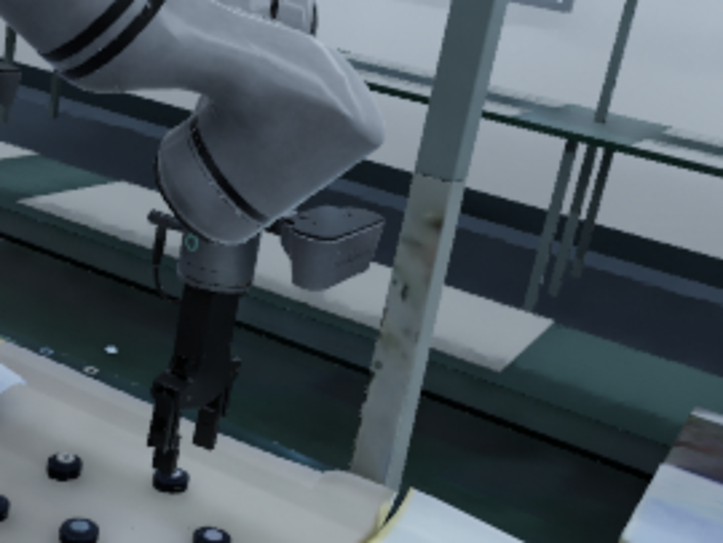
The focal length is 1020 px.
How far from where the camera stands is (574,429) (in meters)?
1.163

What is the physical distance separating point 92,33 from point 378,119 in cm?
14.3

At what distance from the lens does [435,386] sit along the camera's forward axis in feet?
3.934

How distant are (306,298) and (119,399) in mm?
444

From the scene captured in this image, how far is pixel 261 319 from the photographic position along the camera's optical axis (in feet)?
4.237

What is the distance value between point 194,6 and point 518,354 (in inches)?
38.42

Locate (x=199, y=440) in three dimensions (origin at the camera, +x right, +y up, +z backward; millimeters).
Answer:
(-130, -135, -811)

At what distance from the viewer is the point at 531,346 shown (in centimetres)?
140.1

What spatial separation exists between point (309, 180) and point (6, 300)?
2.694 ft

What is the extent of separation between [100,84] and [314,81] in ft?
0.315

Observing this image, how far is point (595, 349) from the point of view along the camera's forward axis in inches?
56.88

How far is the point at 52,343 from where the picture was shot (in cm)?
111.3

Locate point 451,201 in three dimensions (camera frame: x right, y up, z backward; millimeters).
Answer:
(71, 56, -822)

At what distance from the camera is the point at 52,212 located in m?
1.540

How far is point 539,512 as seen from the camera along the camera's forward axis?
97.9 centimetres

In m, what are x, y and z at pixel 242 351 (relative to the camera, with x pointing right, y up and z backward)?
(-0.141, -0.095, -1.200)

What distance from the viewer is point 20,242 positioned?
140.0cm
